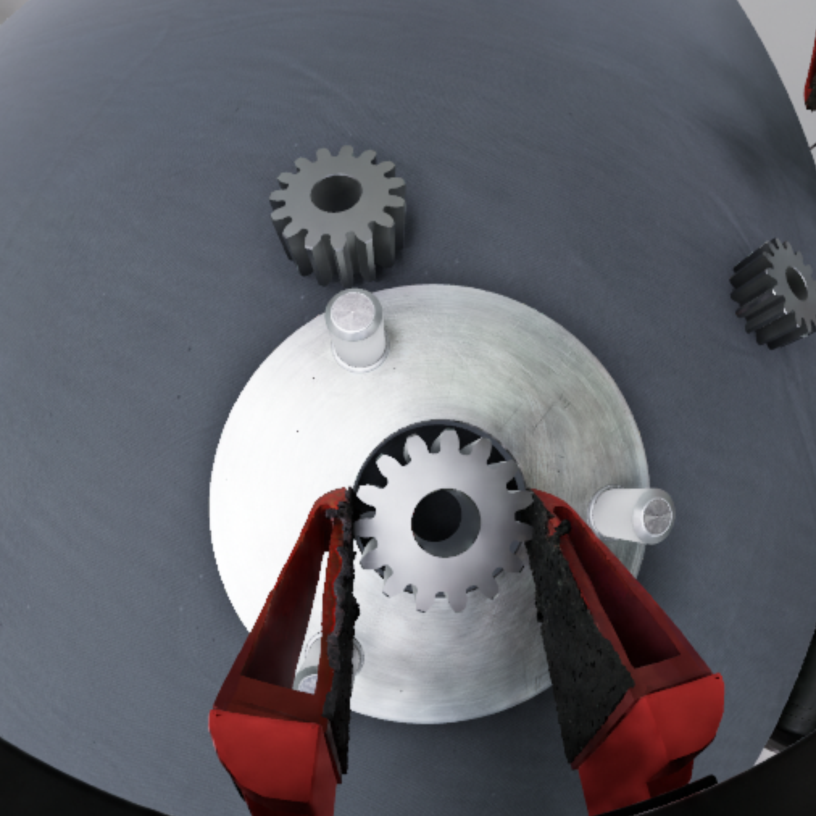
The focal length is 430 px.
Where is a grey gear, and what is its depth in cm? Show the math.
Location: (463, 481)
Endpoints: (442, 432), (442, 591)
Size in pixels = 591 − 432 = 159 px
True size ≈ 3.6 cm
Distance from the camera = focal length × true size ÷ size in pixels = 430 × 3.6 ÷ 159 = 9.7 cm
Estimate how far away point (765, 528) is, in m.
0.119
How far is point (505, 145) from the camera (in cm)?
15.2
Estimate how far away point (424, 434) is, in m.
0.130
